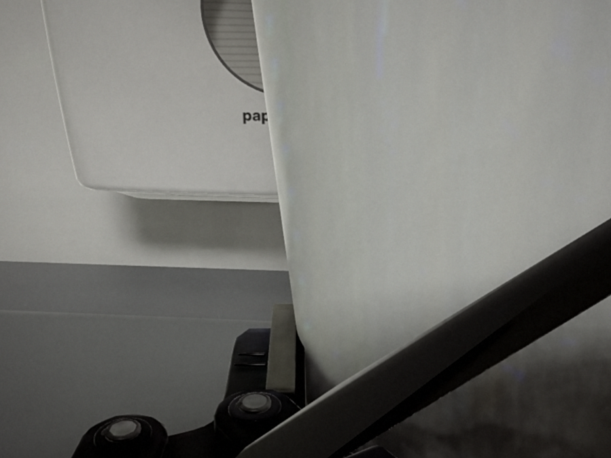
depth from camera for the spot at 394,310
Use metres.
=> 0.108
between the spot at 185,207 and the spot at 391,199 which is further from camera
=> spot at 185,207
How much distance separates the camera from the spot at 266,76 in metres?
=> 0.119
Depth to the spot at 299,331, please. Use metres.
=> 0.135
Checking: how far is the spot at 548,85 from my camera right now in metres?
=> 0.088
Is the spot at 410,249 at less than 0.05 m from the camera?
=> No.
